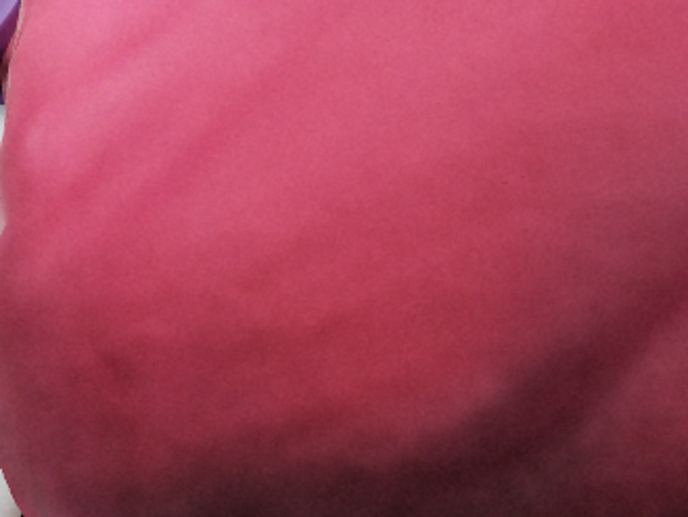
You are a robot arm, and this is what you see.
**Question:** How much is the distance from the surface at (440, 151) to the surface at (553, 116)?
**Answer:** 0.9cm.

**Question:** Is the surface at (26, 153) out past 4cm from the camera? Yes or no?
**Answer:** Yes.

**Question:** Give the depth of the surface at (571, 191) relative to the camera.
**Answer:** 4.1cm.

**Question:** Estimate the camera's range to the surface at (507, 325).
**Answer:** 4.2cm.

